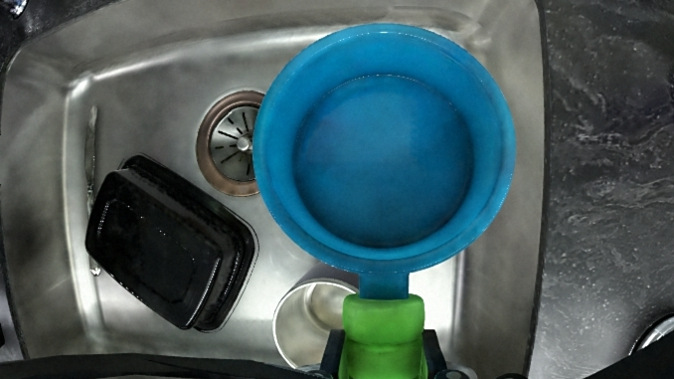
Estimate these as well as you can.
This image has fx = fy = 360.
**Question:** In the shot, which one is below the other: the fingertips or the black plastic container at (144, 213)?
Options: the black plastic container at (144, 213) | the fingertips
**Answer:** the fingertips

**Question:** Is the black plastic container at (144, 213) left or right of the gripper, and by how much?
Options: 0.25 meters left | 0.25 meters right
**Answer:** 0.25 meters left

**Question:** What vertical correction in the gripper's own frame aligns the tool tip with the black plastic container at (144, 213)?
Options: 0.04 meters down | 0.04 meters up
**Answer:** 0.04 meters up

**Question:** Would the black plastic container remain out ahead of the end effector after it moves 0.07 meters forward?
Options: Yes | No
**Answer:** Yes

